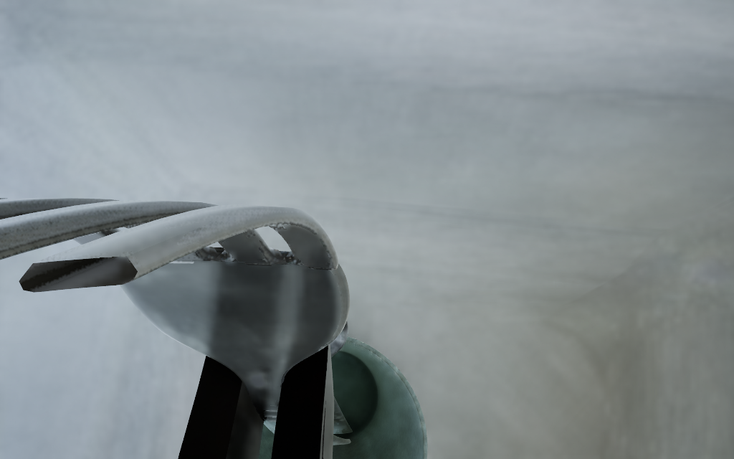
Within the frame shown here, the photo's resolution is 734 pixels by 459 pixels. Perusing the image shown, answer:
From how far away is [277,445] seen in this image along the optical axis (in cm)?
7.6

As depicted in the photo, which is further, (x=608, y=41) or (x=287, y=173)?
(x=287, y=173)

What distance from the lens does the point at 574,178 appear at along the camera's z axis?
0.248 metres

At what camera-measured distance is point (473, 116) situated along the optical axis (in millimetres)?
201

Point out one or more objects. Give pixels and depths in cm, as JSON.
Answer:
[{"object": "fork", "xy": [305, 287], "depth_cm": 6.3}]

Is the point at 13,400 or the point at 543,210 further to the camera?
the point at 543,210

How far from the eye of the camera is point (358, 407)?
336 millimetres

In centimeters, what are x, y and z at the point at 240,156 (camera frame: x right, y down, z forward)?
(-6.1, -3.5, 26.2)

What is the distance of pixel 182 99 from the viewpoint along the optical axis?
0.690 ft

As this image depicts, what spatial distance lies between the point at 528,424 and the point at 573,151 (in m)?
0.193

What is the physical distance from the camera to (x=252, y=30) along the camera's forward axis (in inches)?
6.77

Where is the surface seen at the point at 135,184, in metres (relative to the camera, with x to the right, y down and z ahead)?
(-0.125, -0.024, 0.292)

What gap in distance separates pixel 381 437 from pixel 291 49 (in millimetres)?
208

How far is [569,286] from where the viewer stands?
0.343 m

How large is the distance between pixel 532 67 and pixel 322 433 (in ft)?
0.452

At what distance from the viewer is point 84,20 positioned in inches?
6.87

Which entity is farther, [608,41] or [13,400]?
[13,400]
